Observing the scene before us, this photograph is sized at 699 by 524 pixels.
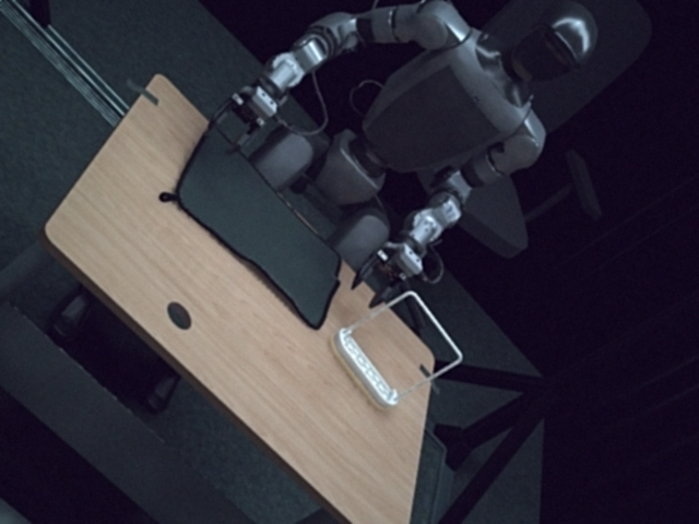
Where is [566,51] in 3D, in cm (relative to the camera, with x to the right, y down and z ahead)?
(37.7, -36.6, 211.3)

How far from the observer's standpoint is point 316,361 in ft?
6.923

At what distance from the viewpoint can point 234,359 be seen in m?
1.926

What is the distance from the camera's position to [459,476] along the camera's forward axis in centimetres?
361.0

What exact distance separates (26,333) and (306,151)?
675 mm

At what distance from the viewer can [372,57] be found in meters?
4.039

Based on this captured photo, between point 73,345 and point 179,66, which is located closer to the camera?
point 73,345

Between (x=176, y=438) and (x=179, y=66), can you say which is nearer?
(x=176, y=438)

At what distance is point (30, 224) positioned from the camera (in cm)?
275.1

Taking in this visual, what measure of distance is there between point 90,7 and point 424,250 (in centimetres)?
164.8

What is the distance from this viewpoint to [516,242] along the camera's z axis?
362.2 centimetres

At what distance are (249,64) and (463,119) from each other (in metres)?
1.915

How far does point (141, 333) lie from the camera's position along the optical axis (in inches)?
70.81

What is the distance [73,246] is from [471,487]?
1.777 metres

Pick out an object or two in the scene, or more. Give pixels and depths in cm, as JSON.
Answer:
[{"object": "small white rack", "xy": [352, 352], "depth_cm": 219.7}]

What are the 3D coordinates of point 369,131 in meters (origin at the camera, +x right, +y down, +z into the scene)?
(0.039, -0.253, 2.351)

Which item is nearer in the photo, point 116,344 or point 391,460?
point 391,460

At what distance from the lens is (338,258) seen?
2364 millimetres
